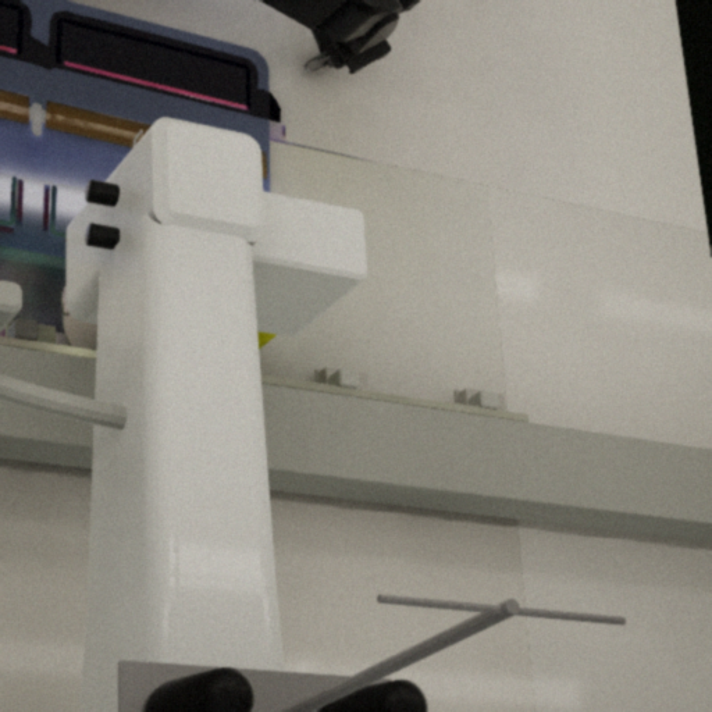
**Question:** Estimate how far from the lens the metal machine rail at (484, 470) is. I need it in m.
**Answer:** Roughly 2.32 m from the viewpoint.

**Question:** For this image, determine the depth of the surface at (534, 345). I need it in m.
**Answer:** Around 2.53 m.

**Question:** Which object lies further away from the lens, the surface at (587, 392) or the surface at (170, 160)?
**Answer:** The surface at (587, 392), it's more distant.

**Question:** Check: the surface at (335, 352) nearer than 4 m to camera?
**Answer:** Yes

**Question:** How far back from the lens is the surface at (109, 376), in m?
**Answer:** About 1.90 m.

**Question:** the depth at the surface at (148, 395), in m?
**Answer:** Depth: 1.80 m.

